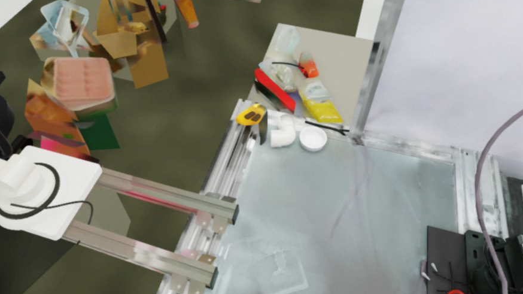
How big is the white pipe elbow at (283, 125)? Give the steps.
True span ≈ 7.1 cm
Edge pixels: (283, 114), (283, 145)
Span in the image = 145 − 114 = 31 px
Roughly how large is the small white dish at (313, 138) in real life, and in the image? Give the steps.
True span ≈ 5.9 cm
Edge pixels: (299, 138), (326, 138)
Span in the image = 326 − 299 = 27 px
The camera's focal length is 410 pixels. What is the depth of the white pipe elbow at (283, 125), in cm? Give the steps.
Distance from the camera = focal length × true span / span in the image = 410 × 7.1 / 31 = 93.9 cm
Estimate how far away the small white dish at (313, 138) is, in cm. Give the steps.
Distance from the camera = focal length × true span / span in the image = 410 × 5.9 / 27 = 89.6 cm
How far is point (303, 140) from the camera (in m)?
0.907
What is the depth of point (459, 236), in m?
0.758
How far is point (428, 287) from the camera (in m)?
0.698
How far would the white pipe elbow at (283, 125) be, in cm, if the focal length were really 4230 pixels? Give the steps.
Distance from the camera = focal length × true span / span in the image = 4230 × 7.1 / 31 = 968.8 cm
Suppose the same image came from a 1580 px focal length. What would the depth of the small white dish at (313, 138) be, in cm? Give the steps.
Distance from the camera = focal length × true span / span in the image = 1580 × 5.9 / 27 = 345.3 cm
